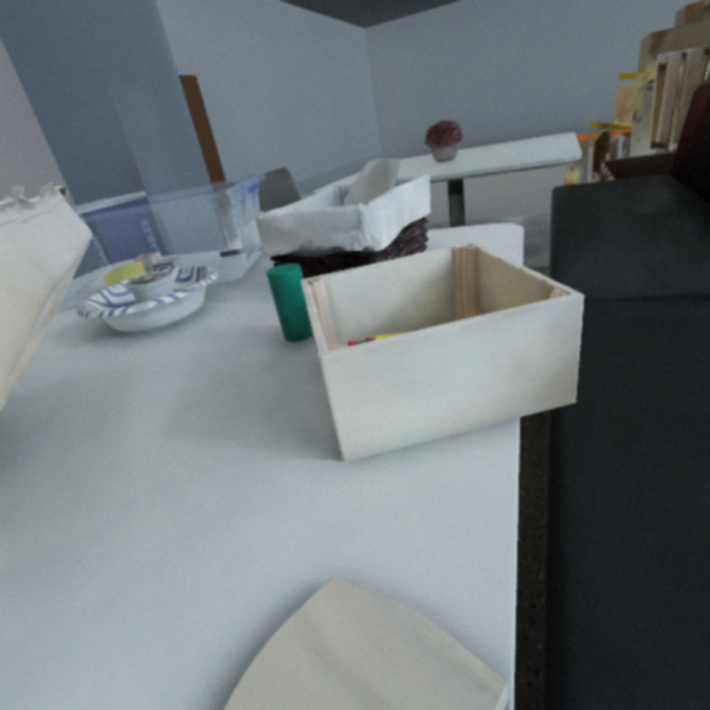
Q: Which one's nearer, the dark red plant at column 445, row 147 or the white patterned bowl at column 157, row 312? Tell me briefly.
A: The white patterned bowl.
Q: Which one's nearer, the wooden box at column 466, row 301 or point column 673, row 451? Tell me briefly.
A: The wooden box at column 466, row 301.
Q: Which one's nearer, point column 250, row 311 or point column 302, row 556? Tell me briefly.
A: Point column 302, row 556.
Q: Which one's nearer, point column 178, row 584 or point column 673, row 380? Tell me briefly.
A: Point column 178, row 584.
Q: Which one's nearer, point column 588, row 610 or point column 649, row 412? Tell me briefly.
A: Point column 588, row 610.
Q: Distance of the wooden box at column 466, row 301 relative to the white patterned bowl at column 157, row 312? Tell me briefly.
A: Somewhere around 31.1 centimeters.
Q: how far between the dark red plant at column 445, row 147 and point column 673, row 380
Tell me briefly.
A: It comes to 109.2 centimeters.
